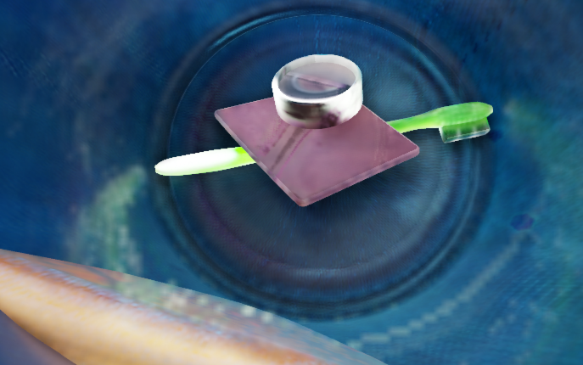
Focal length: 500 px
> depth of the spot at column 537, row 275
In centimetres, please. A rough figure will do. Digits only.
17
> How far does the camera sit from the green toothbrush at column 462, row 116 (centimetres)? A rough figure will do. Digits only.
26
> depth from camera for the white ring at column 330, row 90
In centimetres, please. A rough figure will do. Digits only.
26
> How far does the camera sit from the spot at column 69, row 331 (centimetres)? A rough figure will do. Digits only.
11
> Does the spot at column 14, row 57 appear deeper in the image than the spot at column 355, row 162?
no
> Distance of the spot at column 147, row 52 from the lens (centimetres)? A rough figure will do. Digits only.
27
